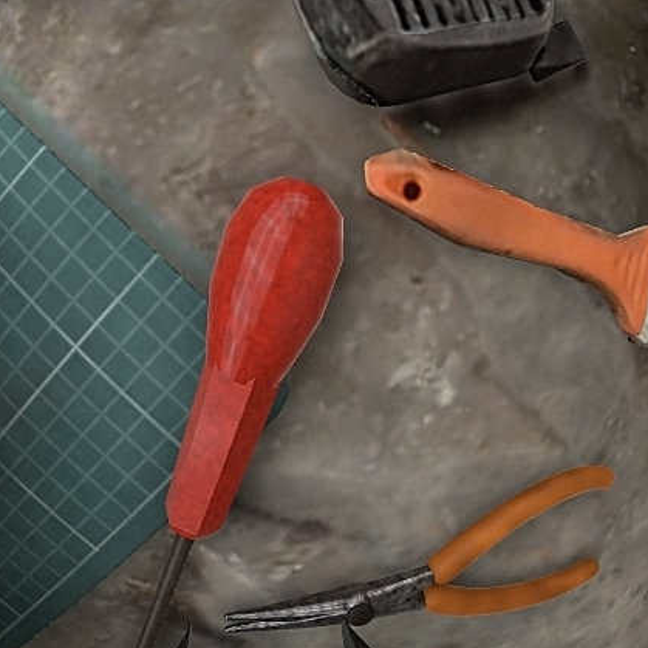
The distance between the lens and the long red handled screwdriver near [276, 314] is 0.133 m.
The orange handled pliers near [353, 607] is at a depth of 0.169 m.
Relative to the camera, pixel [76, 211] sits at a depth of 0.148 m.
